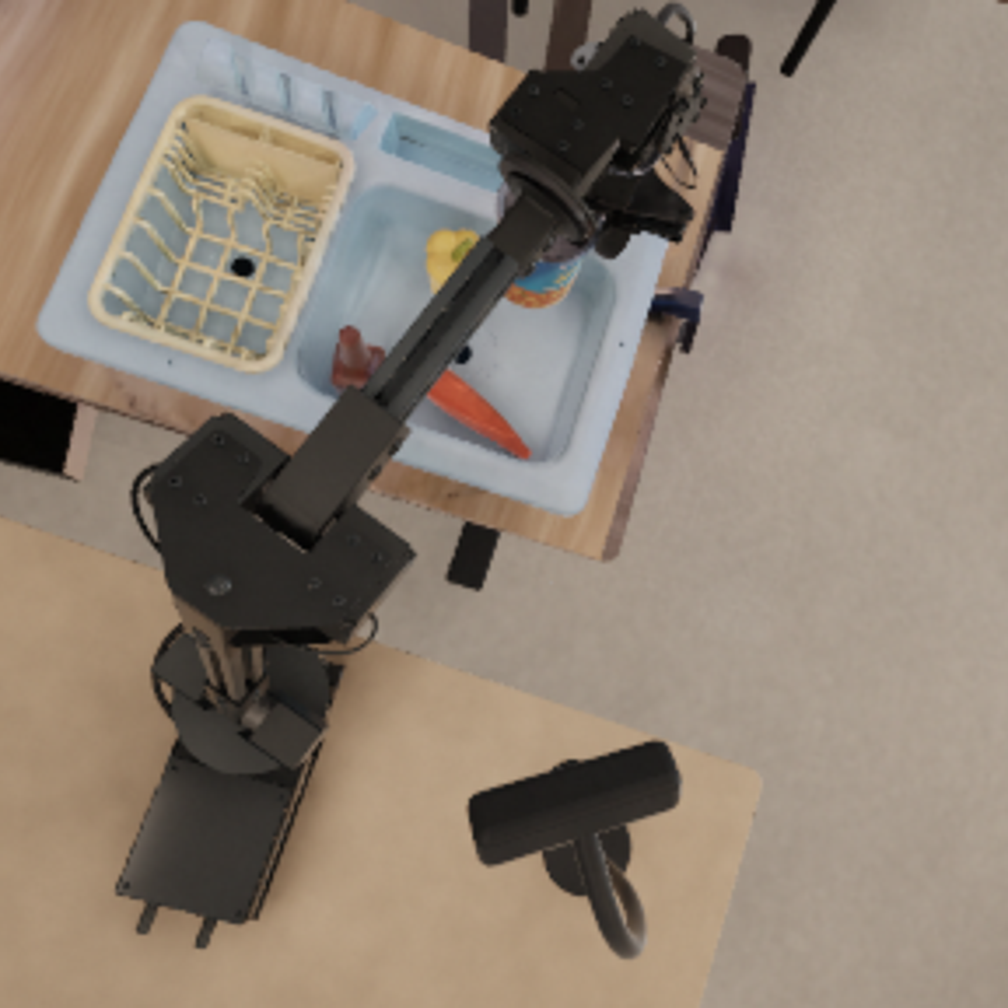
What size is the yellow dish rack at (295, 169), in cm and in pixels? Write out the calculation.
Real size ≈ 18.4 cm
Edges: (176, 349), (269, 115)
Size in the image = √((269 - 176)² + (349 - 115)²) = 252 px
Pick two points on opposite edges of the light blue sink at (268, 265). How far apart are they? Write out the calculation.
Real size ≈ 26.3 cm
Edges: (215, 402), (342, 77)
Size in the image = √((342 - 215)² + (402 - 77)²) = 349 px
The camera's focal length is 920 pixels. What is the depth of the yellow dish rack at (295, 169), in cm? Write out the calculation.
Distance from the camera = focal length · real size / size in the image = 920 · 18.4 / 252 = 67.2 cm
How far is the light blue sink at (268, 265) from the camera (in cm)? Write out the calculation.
Distance from the camera = focal length · real size / size in the image = 920 · 26.3 / 349 = 69.3 cm
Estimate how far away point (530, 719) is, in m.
0.75
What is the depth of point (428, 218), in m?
0.71
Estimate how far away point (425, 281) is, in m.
0.73
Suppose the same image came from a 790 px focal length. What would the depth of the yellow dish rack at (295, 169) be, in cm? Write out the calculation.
Distance from the camera = focal length · real size / size in the image = 790 · 18.4 / 252 = 57.7 cm
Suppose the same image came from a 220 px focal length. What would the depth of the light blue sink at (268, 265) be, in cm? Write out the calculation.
Distance from the camera = focal length · real size / size in the image = 220 · 26.3 / 349 = 16.6 cm
